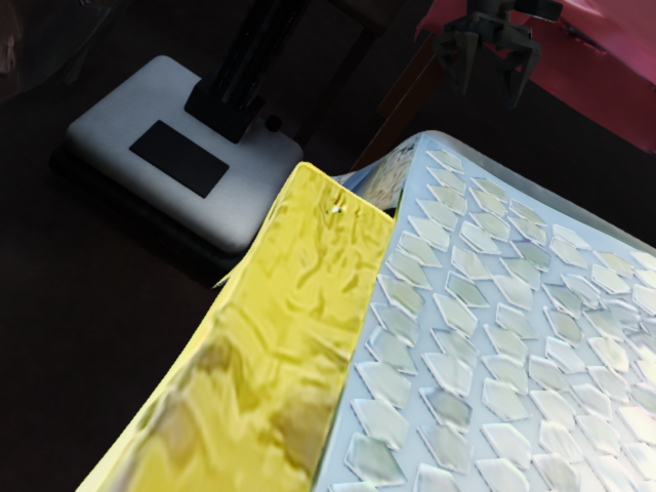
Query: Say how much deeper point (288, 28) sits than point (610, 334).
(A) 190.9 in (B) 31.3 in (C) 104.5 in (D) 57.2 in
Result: B
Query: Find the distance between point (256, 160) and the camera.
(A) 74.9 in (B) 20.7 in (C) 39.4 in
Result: A
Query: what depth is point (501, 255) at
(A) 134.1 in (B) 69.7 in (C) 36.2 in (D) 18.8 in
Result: C
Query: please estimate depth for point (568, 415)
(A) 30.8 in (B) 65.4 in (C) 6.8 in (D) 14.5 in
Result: A
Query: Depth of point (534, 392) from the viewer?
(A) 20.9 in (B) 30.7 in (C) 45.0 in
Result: B
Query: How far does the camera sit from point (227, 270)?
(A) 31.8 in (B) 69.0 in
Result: B
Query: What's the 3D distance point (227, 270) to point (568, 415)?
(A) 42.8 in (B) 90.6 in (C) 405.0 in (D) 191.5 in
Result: A
